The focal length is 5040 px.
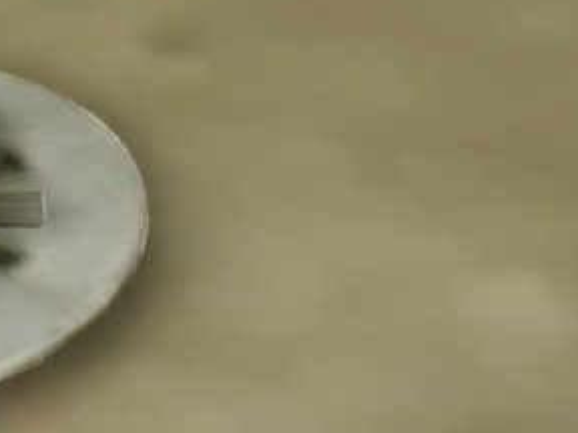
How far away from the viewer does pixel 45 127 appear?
53.9 centimetres

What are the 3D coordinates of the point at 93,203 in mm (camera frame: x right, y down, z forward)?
(-21, -1, 528)

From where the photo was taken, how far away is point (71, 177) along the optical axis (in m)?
0.531

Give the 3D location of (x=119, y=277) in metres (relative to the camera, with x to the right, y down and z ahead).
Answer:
(-0.017, 0.006, 0.518)

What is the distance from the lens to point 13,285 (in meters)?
0.517

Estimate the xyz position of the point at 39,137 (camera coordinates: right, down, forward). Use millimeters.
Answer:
(-27, -8, 537)

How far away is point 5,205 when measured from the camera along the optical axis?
52.3cm

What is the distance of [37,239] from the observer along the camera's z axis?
1.716ft

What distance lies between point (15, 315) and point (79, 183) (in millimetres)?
23

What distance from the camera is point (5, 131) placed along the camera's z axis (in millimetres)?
538

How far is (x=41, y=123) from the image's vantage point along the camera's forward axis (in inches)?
21.23

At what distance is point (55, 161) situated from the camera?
534mm

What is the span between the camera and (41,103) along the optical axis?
0.542 metres

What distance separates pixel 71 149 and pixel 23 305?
0.089 feet

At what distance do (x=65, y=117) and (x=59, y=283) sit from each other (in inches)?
1.15
